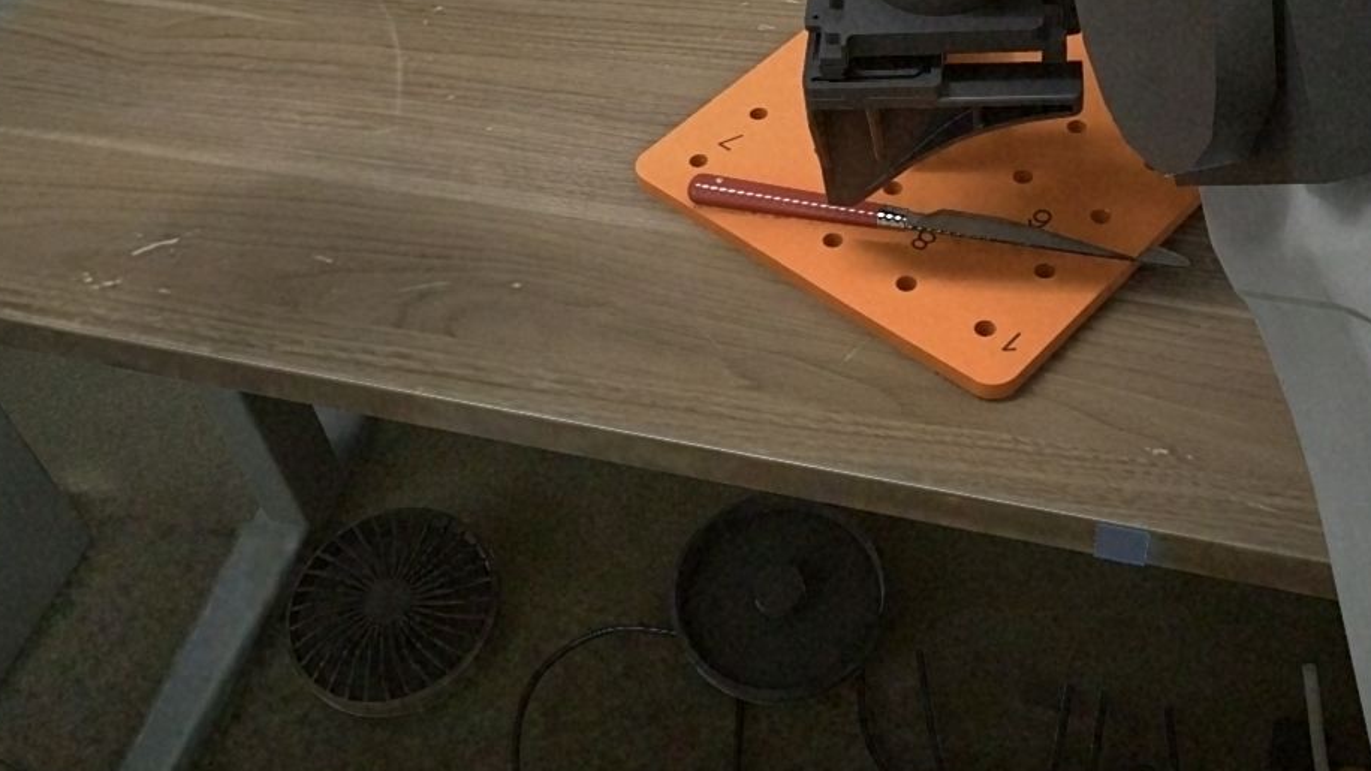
> Looking at the picture, what's the actual width of the black round disc seen at x=374, y=616?
0.21m
> In this picture, how far from the camera is the orange pegboard seen at x=976, y=303?
0.63m
> I'd like to know which is nearer the camera: the black round disc seen at x=374, y=616 or the knife seen at x=1002, y=228.
the knife
